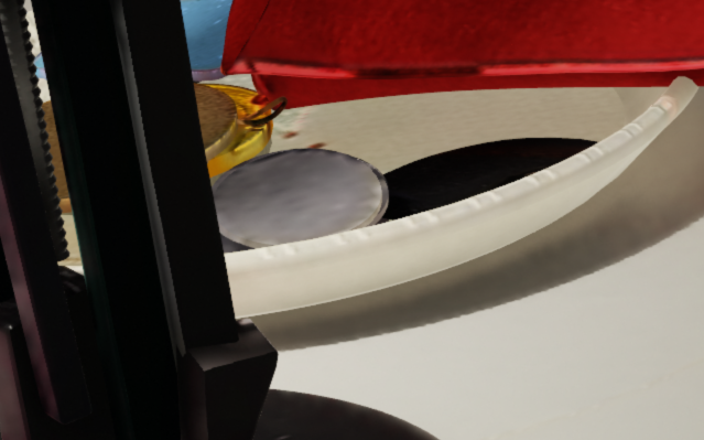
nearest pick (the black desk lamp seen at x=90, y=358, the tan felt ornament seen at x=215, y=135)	black desk lamp
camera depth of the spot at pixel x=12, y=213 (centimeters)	39.0
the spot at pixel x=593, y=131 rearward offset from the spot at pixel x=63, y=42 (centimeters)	27.9
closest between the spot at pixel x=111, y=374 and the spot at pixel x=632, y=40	spot at pixel x=111, y=374
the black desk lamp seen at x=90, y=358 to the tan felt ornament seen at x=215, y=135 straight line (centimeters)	23.8
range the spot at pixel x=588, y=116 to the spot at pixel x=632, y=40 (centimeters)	5.9
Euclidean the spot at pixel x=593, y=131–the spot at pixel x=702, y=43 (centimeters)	6.0
